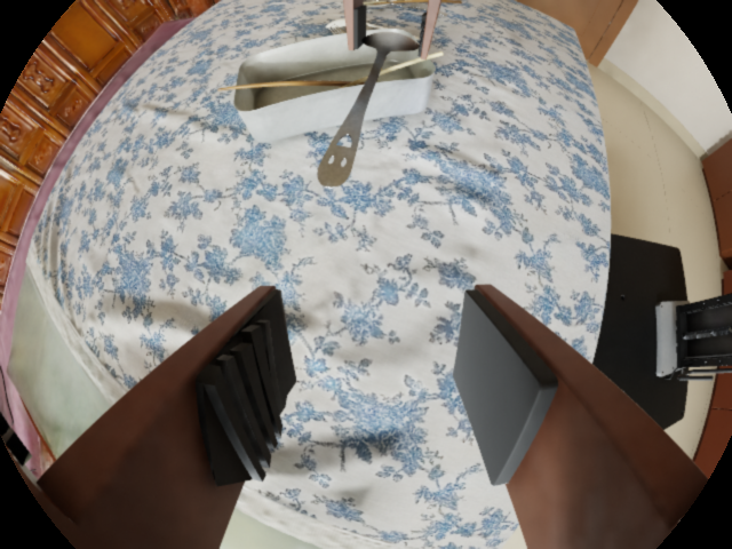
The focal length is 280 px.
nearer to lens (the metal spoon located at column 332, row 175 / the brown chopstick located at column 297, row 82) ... metal spoon
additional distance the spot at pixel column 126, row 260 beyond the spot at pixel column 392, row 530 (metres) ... 0.073
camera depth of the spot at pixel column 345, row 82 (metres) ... 0.263
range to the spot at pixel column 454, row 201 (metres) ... 0.248
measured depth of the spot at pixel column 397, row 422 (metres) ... 0.209
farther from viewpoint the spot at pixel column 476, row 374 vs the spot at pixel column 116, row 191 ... spot at pixel column 116, row 191
